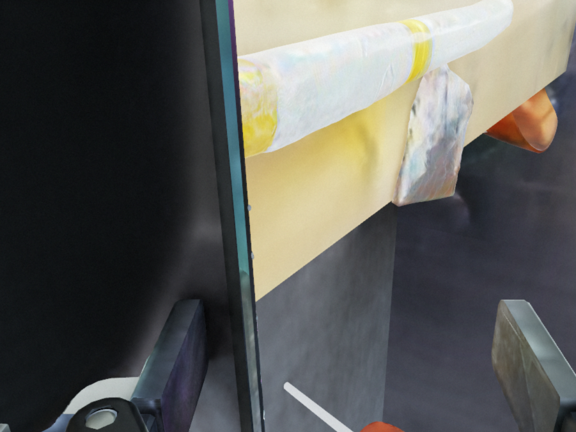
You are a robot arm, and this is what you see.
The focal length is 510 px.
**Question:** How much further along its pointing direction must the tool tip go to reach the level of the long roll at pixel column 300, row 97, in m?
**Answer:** 0.279 meters.

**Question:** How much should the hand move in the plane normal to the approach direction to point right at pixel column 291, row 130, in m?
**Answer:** Go 0.033 meters left and 0.014 meters down.

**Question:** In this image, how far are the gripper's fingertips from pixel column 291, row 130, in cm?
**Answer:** Estimated at 27.1 centimeters.

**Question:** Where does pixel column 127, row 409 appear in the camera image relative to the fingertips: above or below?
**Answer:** In the camera image, pixel column 127, row 409 is below the fingertips.

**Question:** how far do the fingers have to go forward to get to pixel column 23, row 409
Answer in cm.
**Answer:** Around 3.7 centimeters to go.

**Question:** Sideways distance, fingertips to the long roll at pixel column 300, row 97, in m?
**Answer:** I'd say 0.026 meters left.

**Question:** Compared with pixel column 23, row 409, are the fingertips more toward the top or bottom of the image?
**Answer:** The fingertips are closer to the top edge than pixel column 23, row 409.

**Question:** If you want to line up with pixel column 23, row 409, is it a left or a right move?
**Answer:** For pixel column 23, row 409, it's left.

